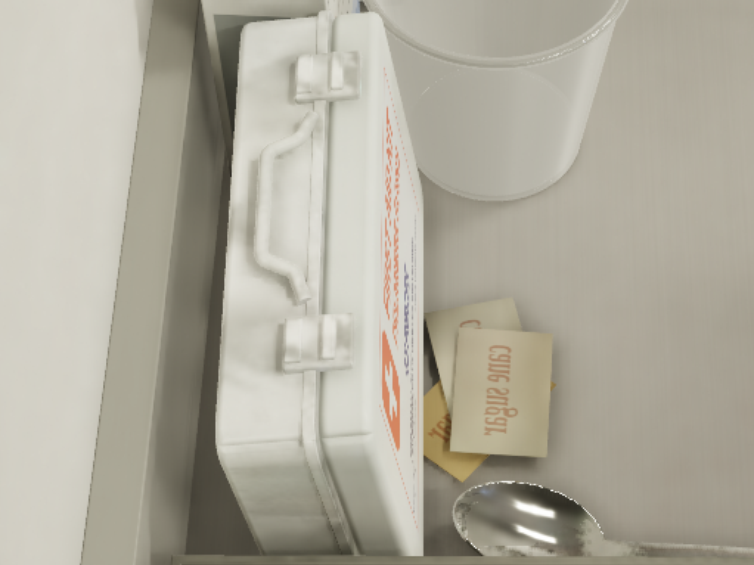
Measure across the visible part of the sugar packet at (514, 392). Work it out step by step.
Actual size ≈ 3.9 cm
Endpoints: (454, 389), (550, 395)
Size in pixels = √((550 − 454)² + (395 − 389)²) = 96 px
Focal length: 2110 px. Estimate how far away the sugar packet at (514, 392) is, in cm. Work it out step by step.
Distance = focal length × actual size ÷ size in pixels = 2110 × 3.9 ÷ 96 = 85.7 cm
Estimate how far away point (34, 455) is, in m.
0.64
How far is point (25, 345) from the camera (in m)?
0.63
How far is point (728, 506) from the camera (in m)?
0.85
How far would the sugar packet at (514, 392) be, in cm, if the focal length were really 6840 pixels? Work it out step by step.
Distance = focal length × actual size ÷ size in pixels = 6840 × 3.9 ÷ 96 = 277.9 cm
